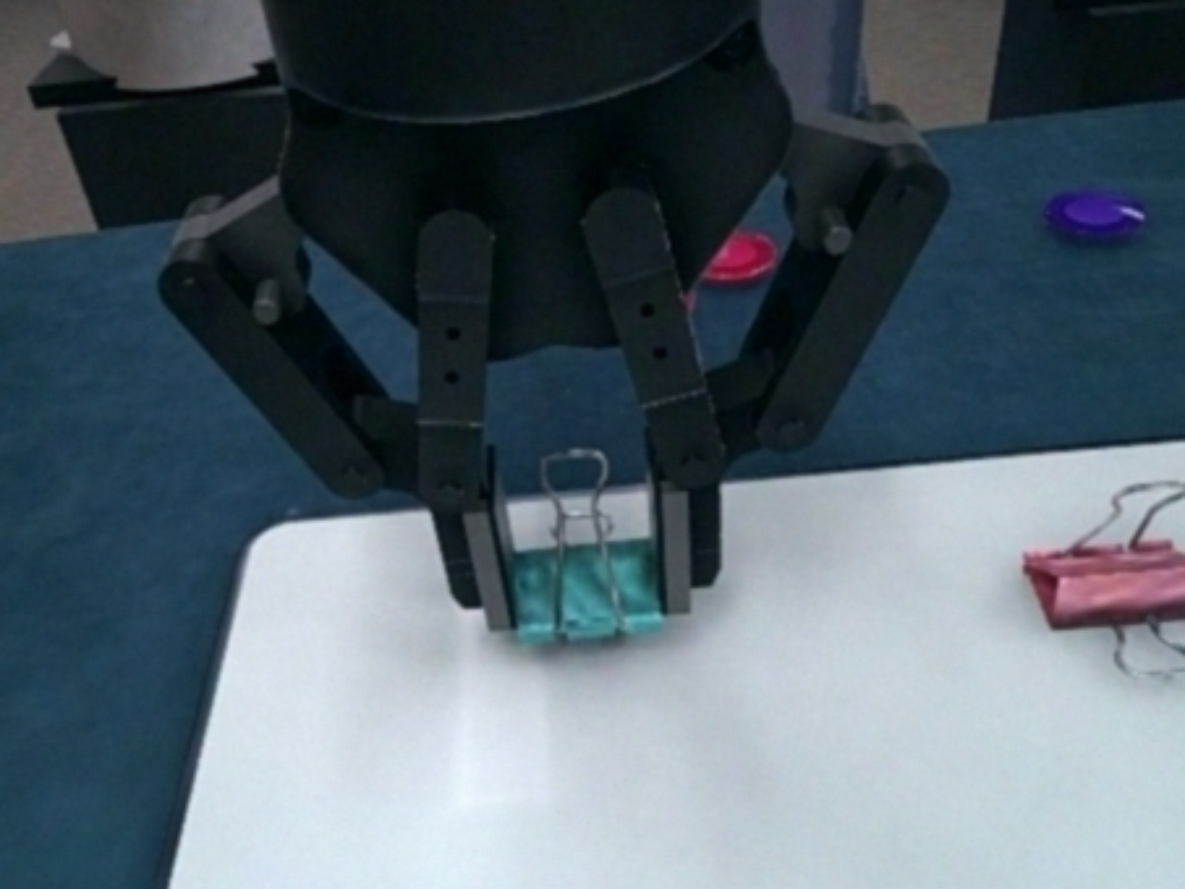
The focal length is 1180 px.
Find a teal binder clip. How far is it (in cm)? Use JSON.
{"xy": [576, 587], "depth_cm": 26.2}
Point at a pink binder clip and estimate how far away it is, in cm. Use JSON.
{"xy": [1110, 594], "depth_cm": 25.2}
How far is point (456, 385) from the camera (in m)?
0.209
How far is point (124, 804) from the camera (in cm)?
26.2
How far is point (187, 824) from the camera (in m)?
0.248
